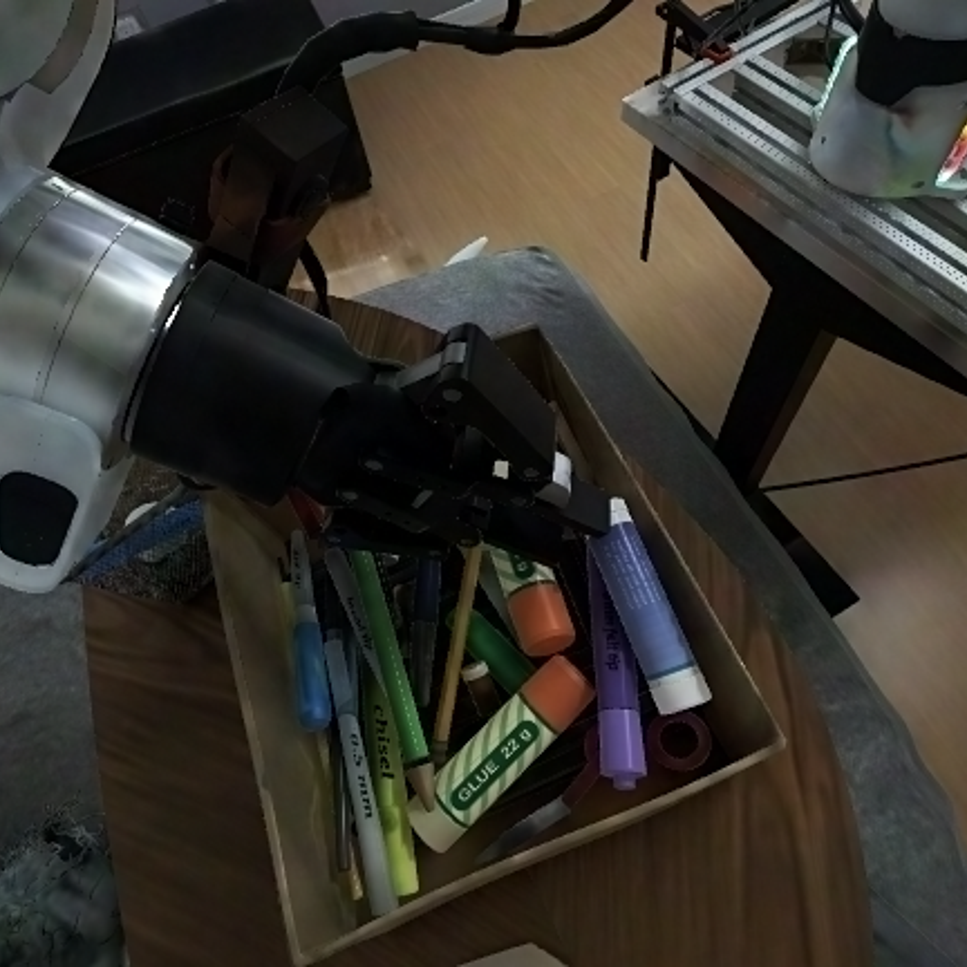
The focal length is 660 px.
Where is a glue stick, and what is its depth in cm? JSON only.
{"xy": [477, 773], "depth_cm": 29.4}
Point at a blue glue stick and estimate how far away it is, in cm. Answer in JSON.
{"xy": [672, 650], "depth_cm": 27.4}
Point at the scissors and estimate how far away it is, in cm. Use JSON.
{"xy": [569, 797], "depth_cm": 29.9}
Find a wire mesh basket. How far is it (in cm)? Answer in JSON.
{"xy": [198, 576], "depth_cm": 42.7}
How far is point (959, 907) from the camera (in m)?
0.681
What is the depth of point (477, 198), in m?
1.912
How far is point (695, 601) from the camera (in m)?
0.278
